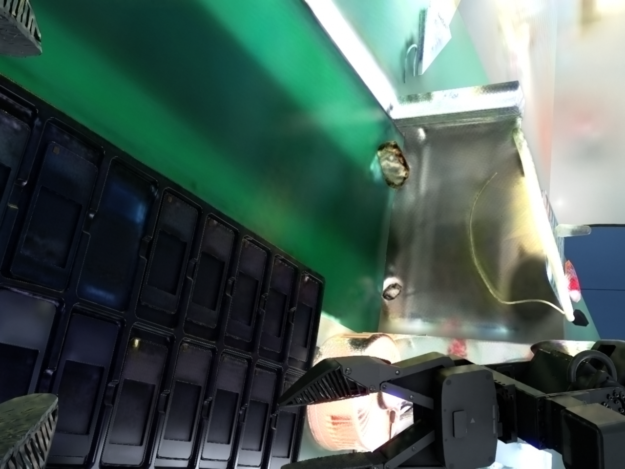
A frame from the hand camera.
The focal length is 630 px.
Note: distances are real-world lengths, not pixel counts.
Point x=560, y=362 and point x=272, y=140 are 0.451m apart.
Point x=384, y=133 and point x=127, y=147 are 0.647m apart.
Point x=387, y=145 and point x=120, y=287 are 0.682m apart.
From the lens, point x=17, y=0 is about 0.149m away.
